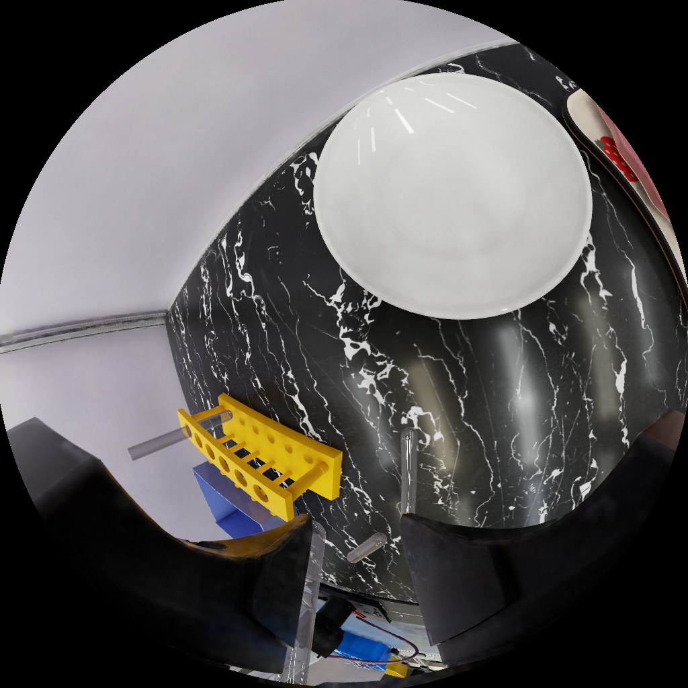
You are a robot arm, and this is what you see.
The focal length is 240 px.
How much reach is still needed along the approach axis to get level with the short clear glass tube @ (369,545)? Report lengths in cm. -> About 9.8 centimeters
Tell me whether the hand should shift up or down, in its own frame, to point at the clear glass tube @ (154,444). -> Down
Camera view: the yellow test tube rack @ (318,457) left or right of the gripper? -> Left
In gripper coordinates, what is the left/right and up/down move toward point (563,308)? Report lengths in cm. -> Right 15.5 centimeters, then up 9.6 centimeters
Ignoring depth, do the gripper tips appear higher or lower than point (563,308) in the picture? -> Lower
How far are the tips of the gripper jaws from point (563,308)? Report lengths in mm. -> About 189 millimeters
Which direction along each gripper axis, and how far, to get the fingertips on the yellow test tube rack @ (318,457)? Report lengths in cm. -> Left 3.5 centimeters, then down 8.1 centimeters, then forward 14.4 centimeters
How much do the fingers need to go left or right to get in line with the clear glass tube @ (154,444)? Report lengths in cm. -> Left 24.6 centimeters
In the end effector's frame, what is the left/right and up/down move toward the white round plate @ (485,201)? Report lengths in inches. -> Right 3.9 inches, then up 6.8 inches
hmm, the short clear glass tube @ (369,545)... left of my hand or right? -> Right
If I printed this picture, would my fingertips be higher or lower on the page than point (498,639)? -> Higher
